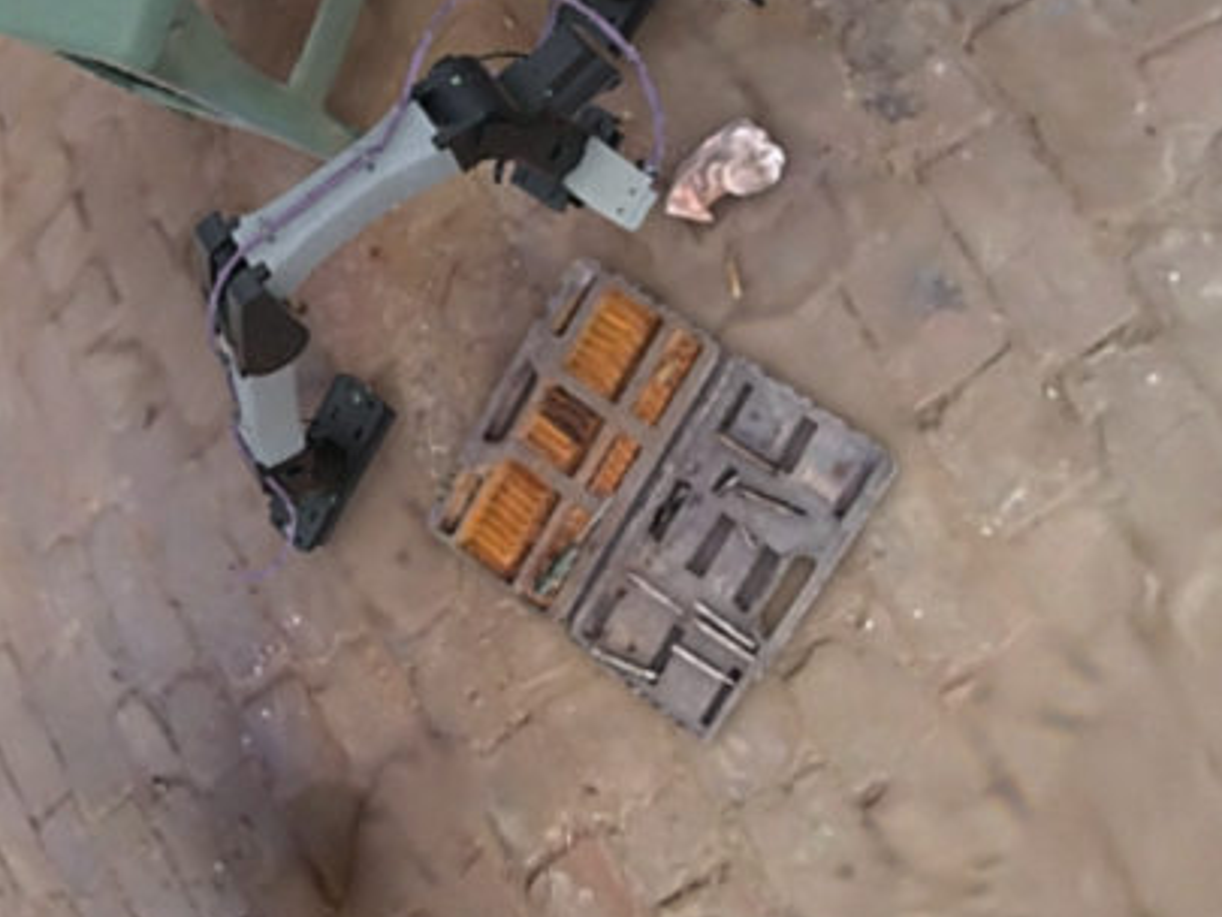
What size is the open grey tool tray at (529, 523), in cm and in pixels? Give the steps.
Real span ≈ 32.3 cm
Opposite edges: (564, 624), (739, 359)
Span in the image = √((739 - 564)² + (624 - 359)²) = 318 px
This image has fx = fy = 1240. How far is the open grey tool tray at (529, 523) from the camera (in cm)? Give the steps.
Distance = focal length · real span / span in the image = 1240 · 32.3 / 318 = 125.9 cm
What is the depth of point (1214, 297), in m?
1.056
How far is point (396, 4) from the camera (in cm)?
130.1
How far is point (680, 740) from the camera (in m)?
1.246
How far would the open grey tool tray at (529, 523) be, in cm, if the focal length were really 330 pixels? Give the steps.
Distance = focal length · real span / span in the image = 330 · 32.3 / 318 = 33.5 cm
